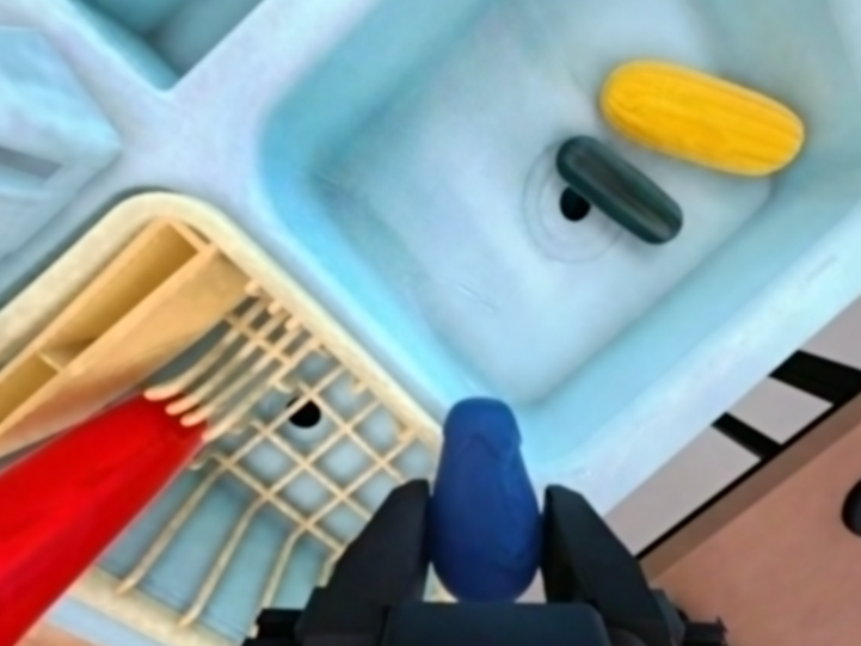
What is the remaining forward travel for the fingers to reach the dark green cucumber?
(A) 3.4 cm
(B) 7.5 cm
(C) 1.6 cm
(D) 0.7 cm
B

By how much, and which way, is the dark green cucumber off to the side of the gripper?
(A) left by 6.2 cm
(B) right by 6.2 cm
B

